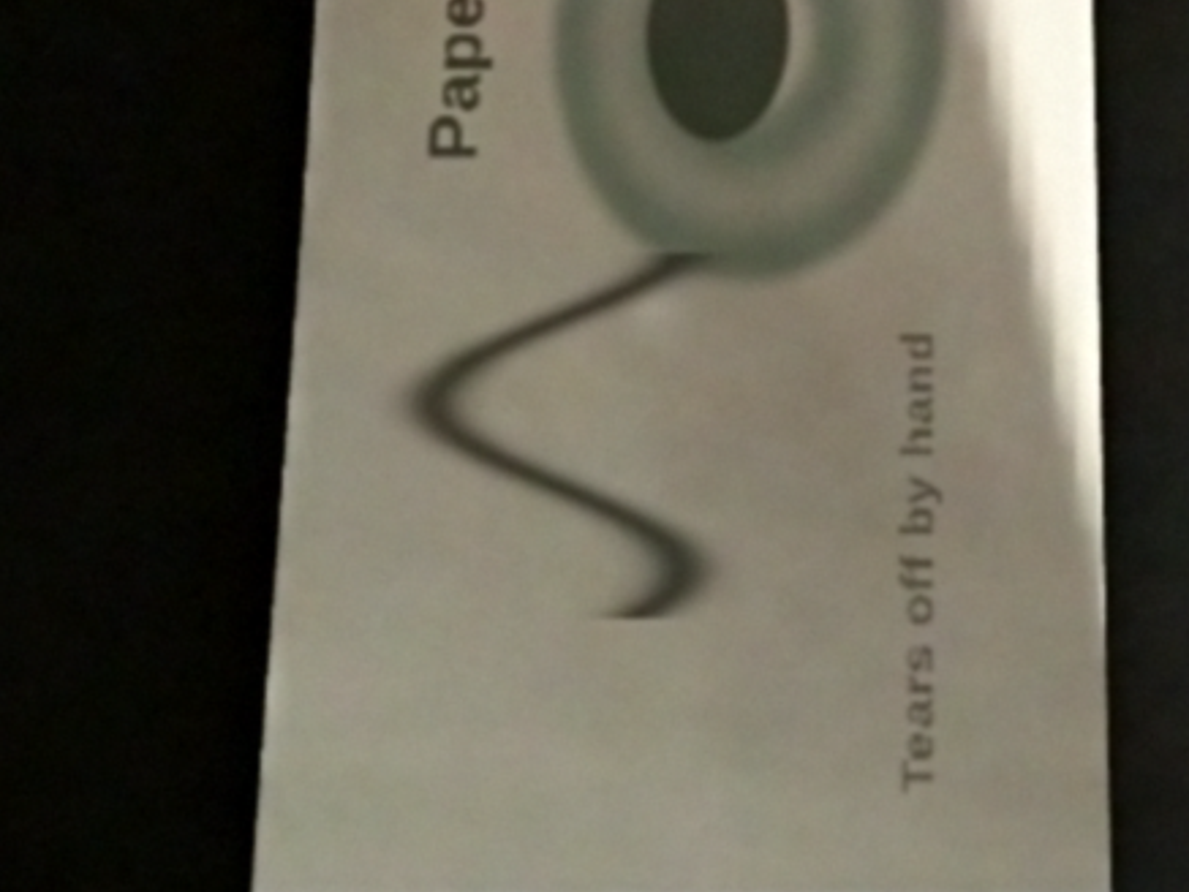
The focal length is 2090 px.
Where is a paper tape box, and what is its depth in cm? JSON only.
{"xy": [662, 471], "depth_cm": 12.4}
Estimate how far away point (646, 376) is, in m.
0.125
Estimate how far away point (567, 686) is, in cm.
12.1
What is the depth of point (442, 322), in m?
0.126
